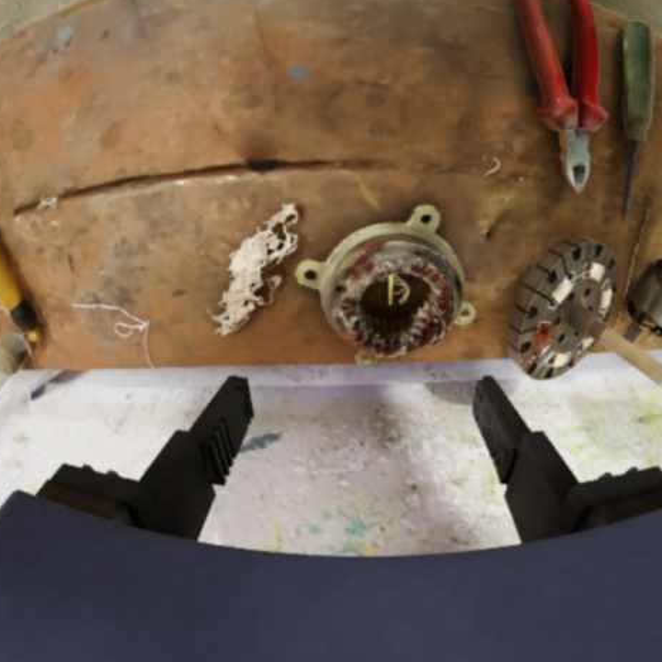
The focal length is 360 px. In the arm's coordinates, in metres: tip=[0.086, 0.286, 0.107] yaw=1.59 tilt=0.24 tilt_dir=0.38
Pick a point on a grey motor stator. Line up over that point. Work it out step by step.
Grey motor stator: at (580, 322)
Going straight down, the gripper lands at: (344, 243)
Gap right in the picture: about 0.184 m
Gap up in the picture: about -0.053 m
Picture right, in the arm's axes = (cos(yaw), sin(yaw)) = (cos(1.59), sin(1.59)) = (-0.019, 1.000)
Picture up, in the arm's axes = (-sin(yaw), cos(yaw)) = (-1.000, -0.019)
Move = gap right * picture right + gap up * picture up = 0.184 * (-0.019, 1.000) + (-0.053) * (-1.000, -0.019) = (0.050, 0.185) m
New position = tip + move = (0.086, 0.286) + (0.050, 0.185) = (0.136, 0.471) m
Length of the move = sqrt(0.050^2 + 0.185^2) = 0.192 m
Lined up before moving (within 0.02 m)? 0.192 >= 0.02, so no
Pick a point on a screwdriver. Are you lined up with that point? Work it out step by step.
Screwdriver: at (642, 46)
Going straight down, the gripper lands at: (344, 243)
Gap right in the picture: about 0.215 m
Gap up in the picture: about 0.172 m
Picture right, in the arm's axes = (cos(yaw), sin(yaw)) = (cos(1.59), sin(1.59)) = (-0.019, 1.000)
Picture up, in the arm's axes = (-sin(yaw), cos(yaw)) = (-1.000, -0.019)
Move = gap right * picture right + gap up * picture up = 0.215 * (-0.019, 1.000) + 0.172 * (-1.000, -0.019) = (-0.176, 0.212) m
New position = tip + move = (0.086, 0.286) + (-0.176, 0.212) = (-0.090, 0.498) m
Length of the move = sqrt((-0.176)^2 + 0.212^2) = 0.276 m
Lined up (within 0.02 m)? 0.276 >= 0.02, so no
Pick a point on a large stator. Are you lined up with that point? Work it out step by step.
Large stator: at (405, 335)
Going straight down, the gripper lands at: (344, 243)
Gap right in the picture: about 0.042 m
Gap up in the picture: about -0.067 m
Picture right, in the arm's axes = (cos(yaw), sin(yaw)) = (cos(1.59), sin(1.59)) = (-0.019, 1.000)
Picture up, in the arm's axes = (-sin(yaw), cos(yaw)) = (-1.000, -0.019)
Move = gap right * picture right + gap up * picture up = 0.042 * (-0.019, 1.000) + (-0.067) * (-1.000, -0.019) = (0.066, 0.043) m
New position = tip + move = (0.086, 0.286) + (0.066, 0.043) = (0.152, 0.329) m
Length of the move = sqrt(0.066^2 + 0.043^2) = 0.079 m
Lined up (within 0.02 m)? 0.079 >= 0.02, so no
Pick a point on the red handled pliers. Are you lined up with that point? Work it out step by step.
Red handled pliers: at (573, 127)
Going straight down, the gripper lands at: (344, 243)
Gap right in the picture: about 0.156 m
Gap up in the picture: about 0.091 m
Picture right, in the arm's axes = (cos(yaw), sin(yaw)) = (cos(1.59), sin(1.59)) = (-0.019, 1.000)
Picture up, in the arm's axes = (-sin(yaw), cos(yaw)) = (-1.000, -0.019)
Move = gap right * picture right + gap up * picture up = 0.156 * (-0.019, 1.000) + 0.091 * (-1.000, -0.019) = (-0.094, 0.154) m
New position = tip + move = (0.086, 0.286) + (-0.094, 0.154) = (-0.008, 0.440) m
Length of the move = sqrt((-0.094)^2 + 0.154^2) = 0.180 m
Lined up (within 0.02 m)? 0.180 >= 0.02, so no
